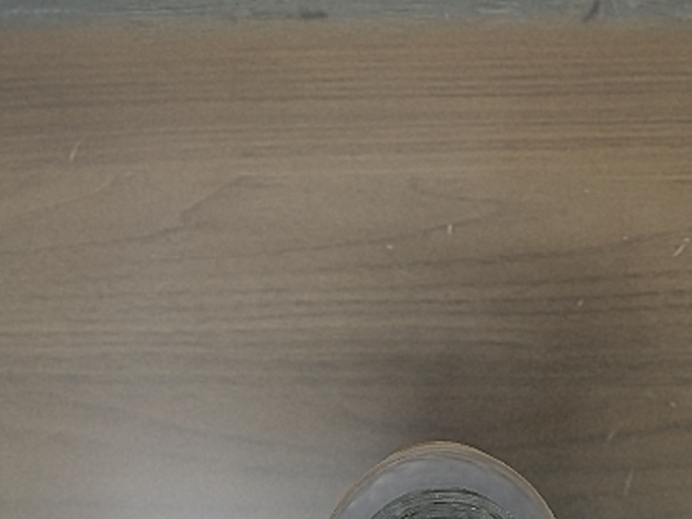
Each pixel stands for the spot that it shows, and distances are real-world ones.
For the log: distance between pixel (467,243) and pixel (469,461)?
12.3 cm
what depth is pixel (91,305) at
25.1 cm
What is the distance between the camera and pixel (72,180)?
26.5 cm
Pixel (465,300) and pixel (469,461): which one is nearer to the camera?
pixel (469,461)
Estimate how far from the lens pixel (467,243) is.
24.0 cm
Find the real distance, not the image one, between pixel (507,114) and pixel (72,180).
16.3 cm
If I'm looking through this camera, how far away is pixel (507,114)?
25.1 cm
